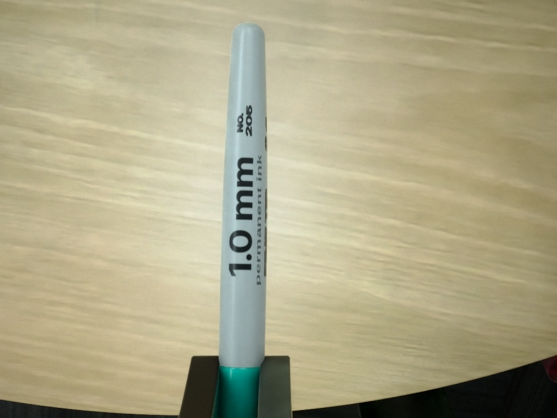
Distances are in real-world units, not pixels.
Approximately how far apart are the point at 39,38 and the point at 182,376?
0.174 m

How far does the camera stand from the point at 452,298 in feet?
1.026

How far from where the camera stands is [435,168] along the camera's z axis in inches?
11.24

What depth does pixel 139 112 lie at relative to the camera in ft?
0.903

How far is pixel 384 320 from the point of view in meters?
0.318

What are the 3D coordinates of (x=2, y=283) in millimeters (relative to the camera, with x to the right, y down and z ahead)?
(-130, 35, 309)

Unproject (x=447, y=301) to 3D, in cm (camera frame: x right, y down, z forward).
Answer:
(8.1, 4.4, 31.3)

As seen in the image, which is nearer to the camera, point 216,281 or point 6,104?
point 6,104

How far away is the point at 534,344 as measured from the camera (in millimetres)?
324

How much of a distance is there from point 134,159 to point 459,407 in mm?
1164

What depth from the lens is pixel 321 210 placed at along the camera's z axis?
294mm

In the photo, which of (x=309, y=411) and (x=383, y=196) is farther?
(x=309, y=411)

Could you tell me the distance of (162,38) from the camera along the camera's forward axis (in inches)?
10.34

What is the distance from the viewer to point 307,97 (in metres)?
0.273

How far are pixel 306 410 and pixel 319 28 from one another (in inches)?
44.38

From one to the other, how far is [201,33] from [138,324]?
143 millimetres

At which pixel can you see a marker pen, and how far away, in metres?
(247, 227), 0.158 metres

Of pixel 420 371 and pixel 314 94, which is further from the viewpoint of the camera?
pixel 420 371
